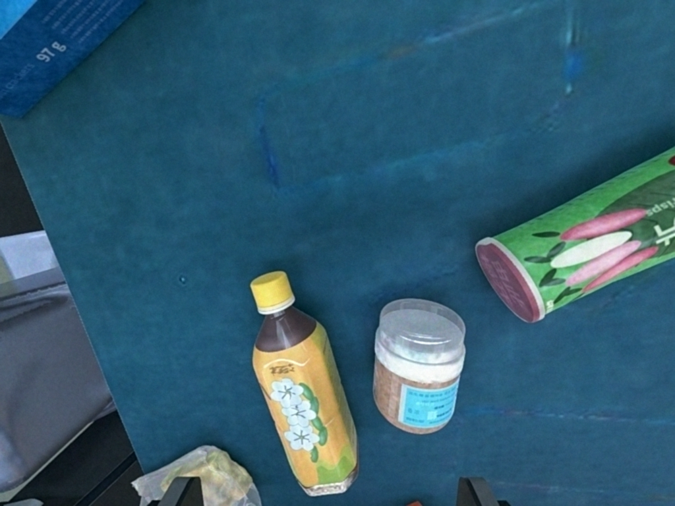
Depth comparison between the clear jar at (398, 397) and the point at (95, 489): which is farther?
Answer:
The point at (95, 489) is further.
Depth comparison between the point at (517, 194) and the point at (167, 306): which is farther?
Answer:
The point at (167, 306) is further.
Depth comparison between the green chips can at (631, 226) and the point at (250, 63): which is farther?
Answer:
The point at (250, 63) is further.
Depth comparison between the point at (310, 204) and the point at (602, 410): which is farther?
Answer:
The point at (602, 410) is further.
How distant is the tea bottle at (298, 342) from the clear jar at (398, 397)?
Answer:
About 0.087 metres, straight-line.
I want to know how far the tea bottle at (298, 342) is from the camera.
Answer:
The tea bottle at (298, 342) sits about 0.214 metres away.
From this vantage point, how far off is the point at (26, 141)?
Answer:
Depth: 0.238 metres.
